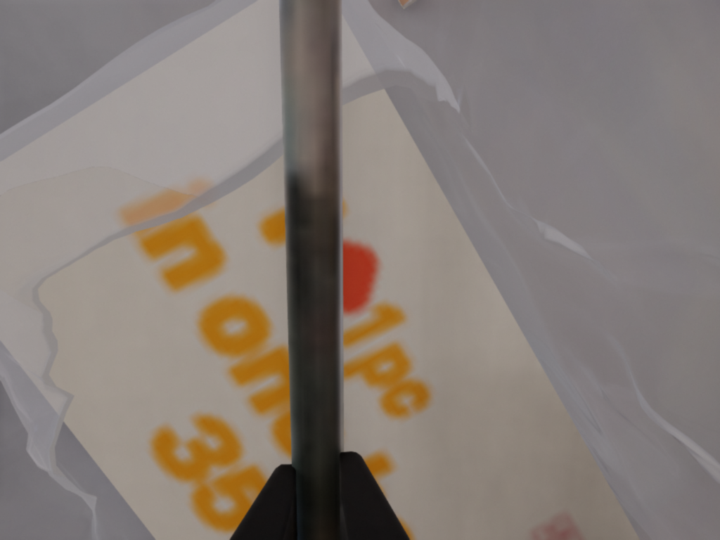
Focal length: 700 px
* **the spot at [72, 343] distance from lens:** 0.162 m.
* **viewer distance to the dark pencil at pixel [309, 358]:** 0.103 m.
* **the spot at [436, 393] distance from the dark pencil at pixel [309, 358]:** 0.076 m.
